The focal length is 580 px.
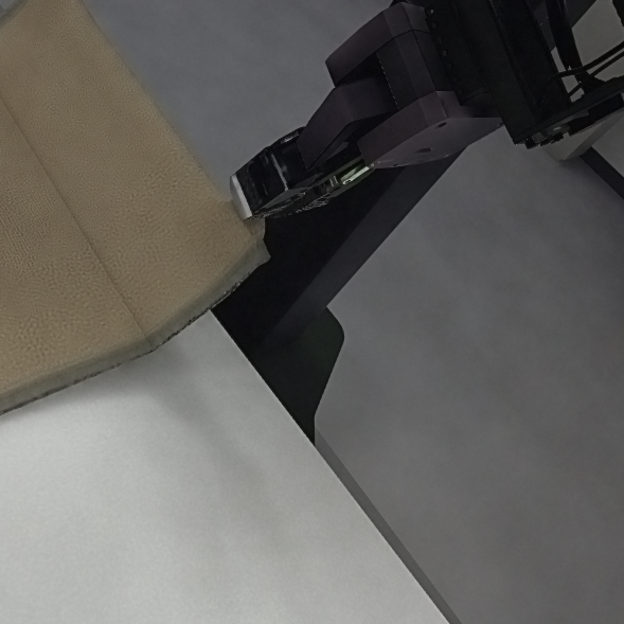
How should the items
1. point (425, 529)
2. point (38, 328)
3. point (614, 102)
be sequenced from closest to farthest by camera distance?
point (614, 102)
point (38, 328)
point (425, 529)

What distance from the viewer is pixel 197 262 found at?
16.05 inches

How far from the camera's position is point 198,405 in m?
0.427

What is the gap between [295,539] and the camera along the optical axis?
0.402m

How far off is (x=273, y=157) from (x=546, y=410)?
204.7 centimetres

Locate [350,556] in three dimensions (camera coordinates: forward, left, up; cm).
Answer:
(41.7, -2.7, -17.5)

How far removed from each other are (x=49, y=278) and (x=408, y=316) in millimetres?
1712

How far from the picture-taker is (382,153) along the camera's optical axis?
262 mm

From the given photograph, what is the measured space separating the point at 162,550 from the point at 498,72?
0.315 meters

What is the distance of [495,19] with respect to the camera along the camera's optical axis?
0.768 ft

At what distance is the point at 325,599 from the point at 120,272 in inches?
10.57

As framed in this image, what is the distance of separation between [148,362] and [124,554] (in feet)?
0.454

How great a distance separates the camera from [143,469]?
1.229 feet

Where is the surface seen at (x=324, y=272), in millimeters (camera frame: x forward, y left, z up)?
(926, -20, 63)

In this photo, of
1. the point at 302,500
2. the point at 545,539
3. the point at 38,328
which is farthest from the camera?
the point at 545,539

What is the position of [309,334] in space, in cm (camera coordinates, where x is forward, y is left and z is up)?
(123.3, 0.5, -4.7)

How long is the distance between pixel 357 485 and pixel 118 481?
3.898ft

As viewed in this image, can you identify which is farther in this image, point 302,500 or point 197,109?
point 197,109

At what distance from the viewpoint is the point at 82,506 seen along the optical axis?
34.1cm

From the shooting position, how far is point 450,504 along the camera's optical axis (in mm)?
1605

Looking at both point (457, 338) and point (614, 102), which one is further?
point (457, 338)

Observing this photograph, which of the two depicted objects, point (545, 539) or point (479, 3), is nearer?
point (479, 3)

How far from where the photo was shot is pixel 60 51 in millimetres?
467
